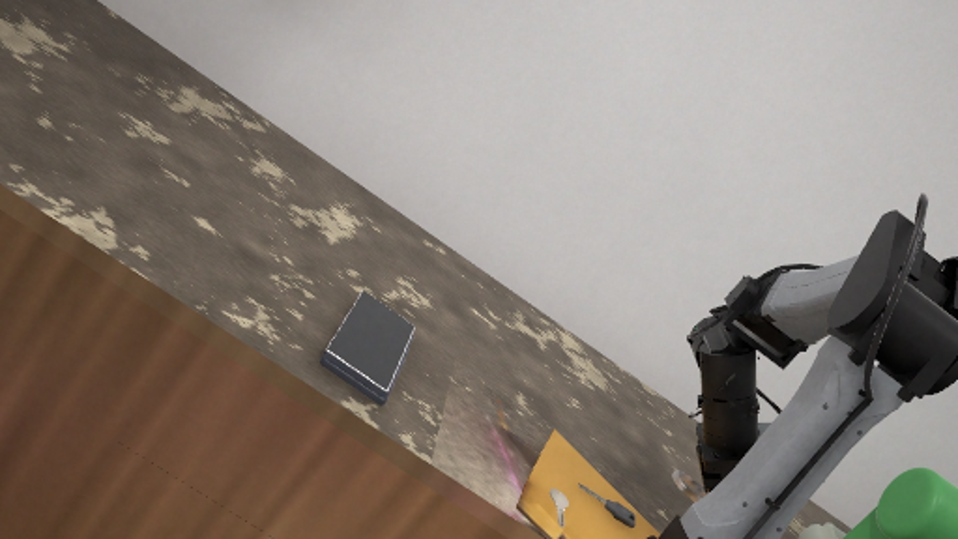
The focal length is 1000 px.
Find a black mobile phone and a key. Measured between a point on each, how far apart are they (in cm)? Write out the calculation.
Black mobile phone: pixel (363, 354), depth ≈ 100.8 cm
Key: pixel (629, 517), depth ≈ 110.9 cm
Gap in the image plane ≈ 34.1 cm
Depth gap = 110.9 - 100.8 = 10.1 cm
Total distance = √(gap in the image plane² + depth gap²) = √(34.1² + 10.1²) = 35.6 cm
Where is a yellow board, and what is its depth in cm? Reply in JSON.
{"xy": [552, 470], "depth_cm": 109.6}
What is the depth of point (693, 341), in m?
1.114
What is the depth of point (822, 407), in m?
0.760
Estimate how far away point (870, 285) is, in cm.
76.0
